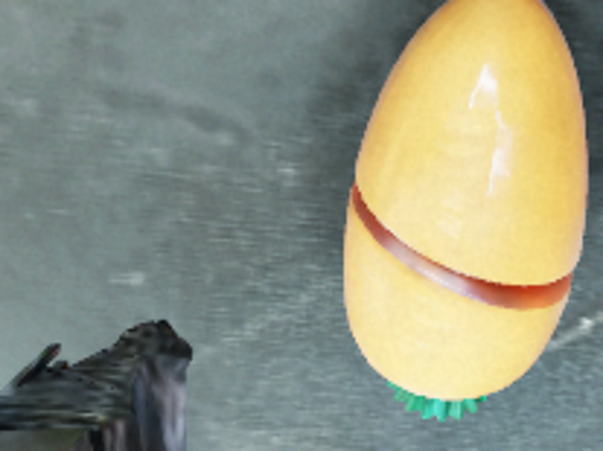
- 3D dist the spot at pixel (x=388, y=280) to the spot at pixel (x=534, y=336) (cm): 2.4
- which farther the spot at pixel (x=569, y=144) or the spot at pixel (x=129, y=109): spot at pixel (x=129, y=109)
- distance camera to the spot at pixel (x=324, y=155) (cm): 23.9
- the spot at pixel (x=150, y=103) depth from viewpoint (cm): 23.2
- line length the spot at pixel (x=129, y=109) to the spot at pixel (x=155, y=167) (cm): 1.3
